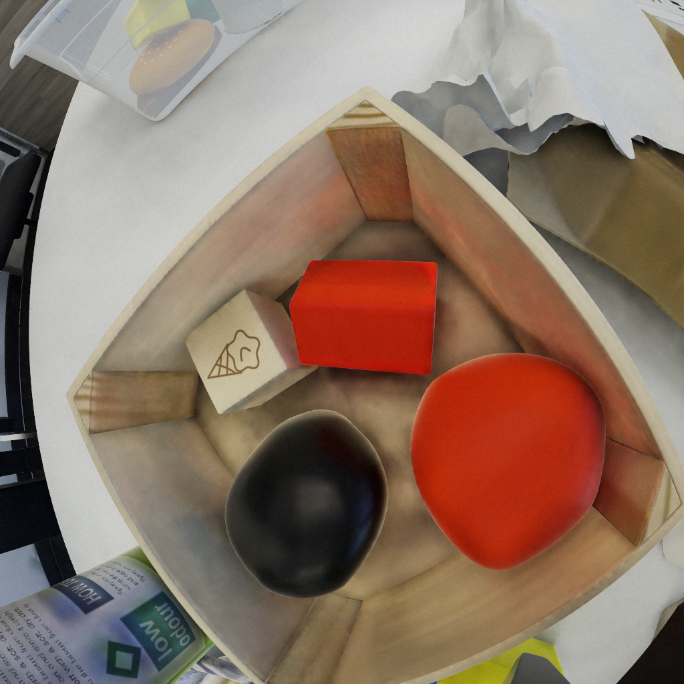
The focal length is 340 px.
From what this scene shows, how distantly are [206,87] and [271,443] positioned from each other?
0.216m

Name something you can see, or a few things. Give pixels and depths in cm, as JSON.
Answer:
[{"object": "dark toy", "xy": [318, 527], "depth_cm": 7.3}, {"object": "red ball", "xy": [477, 441], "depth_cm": 6.7}, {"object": "wooden picture cube", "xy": [252, 340], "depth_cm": 10.2}, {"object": "red block", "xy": [373, 311], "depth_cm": 8.9}]

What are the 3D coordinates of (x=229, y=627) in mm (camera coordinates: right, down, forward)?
(-34, 87, 74)

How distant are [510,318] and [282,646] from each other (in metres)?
0.134

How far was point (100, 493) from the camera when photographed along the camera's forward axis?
161 millimetres

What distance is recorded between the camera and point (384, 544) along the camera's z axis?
115mm

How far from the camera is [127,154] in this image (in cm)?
17.6

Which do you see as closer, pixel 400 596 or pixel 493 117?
pixel 493 117

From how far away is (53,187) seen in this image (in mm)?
207

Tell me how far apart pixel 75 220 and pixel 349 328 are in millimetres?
236

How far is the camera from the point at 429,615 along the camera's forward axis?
80 mm

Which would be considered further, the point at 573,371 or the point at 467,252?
the point at 467,252

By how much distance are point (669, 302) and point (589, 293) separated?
0.122 feet

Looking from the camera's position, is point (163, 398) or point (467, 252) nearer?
point (467, 252)

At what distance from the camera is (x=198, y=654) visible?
0.073m

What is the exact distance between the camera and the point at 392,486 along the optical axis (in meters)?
0.116

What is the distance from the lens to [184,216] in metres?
0.154

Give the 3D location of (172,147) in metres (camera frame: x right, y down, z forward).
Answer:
(-0.102, -0.117, 0.163)
